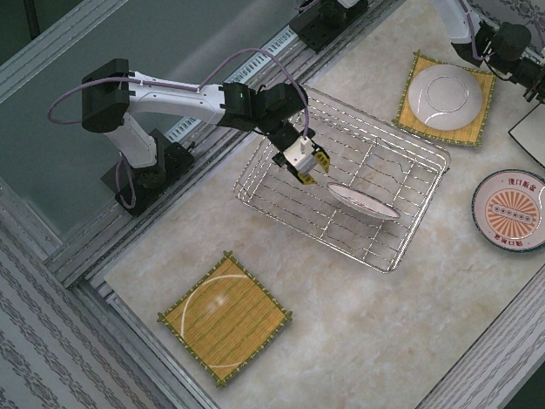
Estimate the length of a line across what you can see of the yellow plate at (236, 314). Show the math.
Real size ≈ 21.1 cm
Edges: (189, 352), (259, 282)
Size in the image = √((259 - 189)² + (352 - 282)²) = 99 px
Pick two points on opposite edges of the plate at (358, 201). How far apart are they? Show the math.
Real size ≈ 17.0 cm
Edges: (325, 186), (398, 218)
Size in the image = √((398 - 325)² + (218 - 186)²) = 80 px
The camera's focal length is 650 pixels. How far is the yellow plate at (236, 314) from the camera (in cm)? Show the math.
Depth = focal length · real size / size in the image = 650 · 21.1 / 99 = 138.5 cm
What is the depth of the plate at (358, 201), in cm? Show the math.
Depth = focal length · real size / size in the image = 650 · 17.0 / 80 = 138.1 cm
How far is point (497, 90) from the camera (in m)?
1.607
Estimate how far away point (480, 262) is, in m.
1.460
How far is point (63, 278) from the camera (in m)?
1.488
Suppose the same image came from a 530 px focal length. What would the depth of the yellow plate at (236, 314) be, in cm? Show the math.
Depth = focal length · real size / size in the image = 530 · 21.1 / 99 = 113.0 cm
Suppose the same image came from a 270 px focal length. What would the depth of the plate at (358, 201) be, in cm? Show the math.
Depth = focal length · real size / size in the image = 270 · 17.0 / 80 = 57.4 cm
